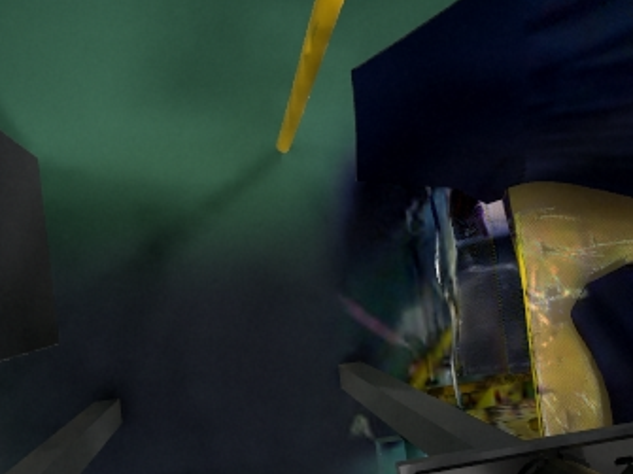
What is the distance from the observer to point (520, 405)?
1208 millimetres

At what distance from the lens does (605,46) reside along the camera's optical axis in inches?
21.87

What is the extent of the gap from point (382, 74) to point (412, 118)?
1.91 inches

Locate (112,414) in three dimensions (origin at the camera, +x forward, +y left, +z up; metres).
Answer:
(1.065, 0.326, -0.284)

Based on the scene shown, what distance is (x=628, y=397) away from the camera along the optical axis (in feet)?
2.260

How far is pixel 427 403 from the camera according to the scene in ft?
2.494

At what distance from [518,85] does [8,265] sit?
2.323 ft

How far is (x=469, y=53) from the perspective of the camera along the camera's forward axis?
55.7 cm

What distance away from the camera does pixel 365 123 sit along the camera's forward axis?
0.608 meters

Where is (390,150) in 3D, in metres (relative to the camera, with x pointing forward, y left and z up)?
(0.631, -0.068, 0.080)

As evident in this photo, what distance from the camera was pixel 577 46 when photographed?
55.3 centimetres

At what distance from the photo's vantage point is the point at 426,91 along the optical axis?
57.8 cm

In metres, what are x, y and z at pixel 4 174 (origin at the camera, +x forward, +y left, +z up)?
(0.962, 0.443, 0.088)

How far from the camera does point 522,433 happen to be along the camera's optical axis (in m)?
1.019
